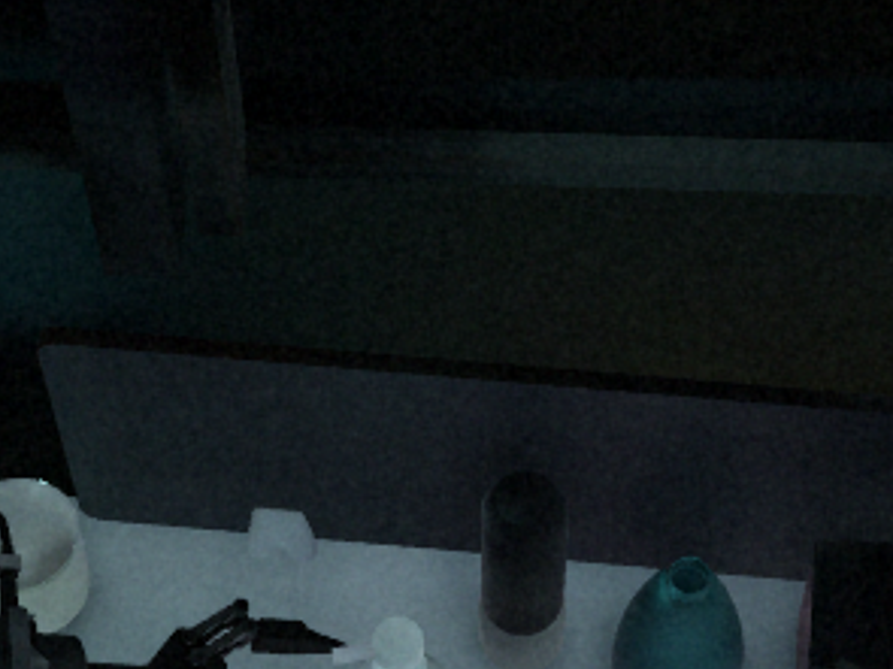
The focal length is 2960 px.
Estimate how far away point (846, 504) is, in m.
1.794
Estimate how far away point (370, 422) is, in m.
1.771
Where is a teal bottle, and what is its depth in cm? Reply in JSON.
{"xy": [679, 649], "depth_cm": 179.9}
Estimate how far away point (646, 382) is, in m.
1.701
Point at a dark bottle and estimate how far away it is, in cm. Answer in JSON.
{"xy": [525, 619], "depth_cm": 182.3}
